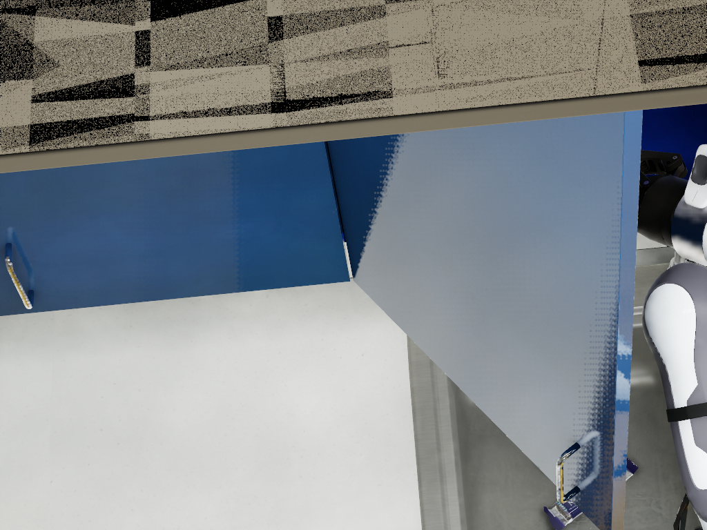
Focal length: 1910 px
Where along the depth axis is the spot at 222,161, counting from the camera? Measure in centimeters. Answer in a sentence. Along the camera's viewing axis, the spot at 222,161 is 208 centimeters out.
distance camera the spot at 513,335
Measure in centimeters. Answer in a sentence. In this image, the depth of the spot at 513,335 is roughly 194 centimeters.
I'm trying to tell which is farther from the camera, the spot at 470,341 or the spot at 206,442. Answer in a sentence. In this photo, of the spot at 470,341 and the spot at 206,442, the more distant one is the spot at 206,442.
